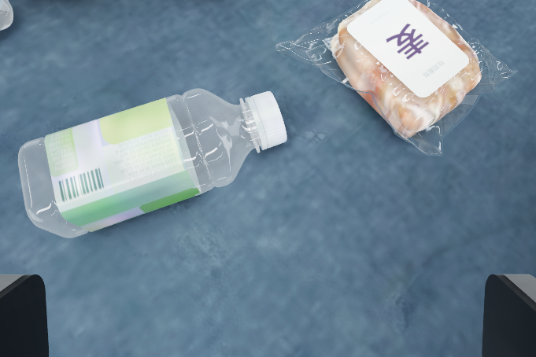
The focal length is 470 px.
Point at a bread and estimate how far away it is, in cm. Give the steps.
Pixel: (429, 90)
Opposite edges: (366, 100), (434, 3)
Span in pixels = √((434 - 366)² + (100 - 3)²) = 118 px
Actual span ≈ 8.2 cm
Distance = focal length · actual span / span in pixels = 470 · 8.2 / 118 = 32.7 cm
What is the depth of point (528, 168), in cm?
32.5
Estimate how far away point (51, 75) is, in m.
0.350
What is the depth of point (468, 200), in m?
0.317
